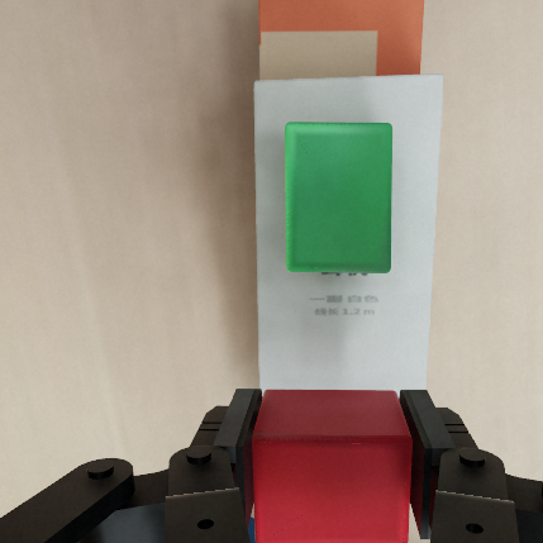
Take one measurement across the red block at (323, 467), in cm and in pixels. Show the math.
Actual size ≈ 3.8 cm
Edges: (253, 467), (411, 467)
Size in the image = 411 − 253 = 158 px
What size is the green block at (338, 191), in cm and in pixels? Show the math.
Actual size ≈ 3.8 cm
Edges: (338, 123), (338, 273)
Size in the image = 273 − 123 = 150 px
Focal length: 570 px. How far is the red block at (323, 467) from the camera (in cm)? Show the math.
Distance = focal length × actual size ÷ size in the image = 570 × 3.8 ÷ 158 = 13.7 cm
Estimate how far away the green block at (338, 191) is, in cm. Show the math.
Distance = focal length × actual size ÷ size in the image = 570 × 3.8 ÷ 150 = 14.4 cm
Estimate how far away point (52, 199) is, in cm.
30.4
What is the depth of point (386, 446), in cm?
13.5
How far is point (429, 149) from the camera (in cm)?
18.1
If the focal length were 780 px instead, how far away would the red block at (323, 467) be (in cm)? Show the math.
Distance = focal length × actual size ÷ size in the image = 780 × 3.8 ÷ 158 = 18.8 cm
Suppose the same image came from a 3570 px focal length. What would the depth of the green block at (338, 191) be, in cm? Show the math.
Distance = focal length × actual size ÷ size in the image = 3570 × 3.8 ÷ 150 = 90.4 cm
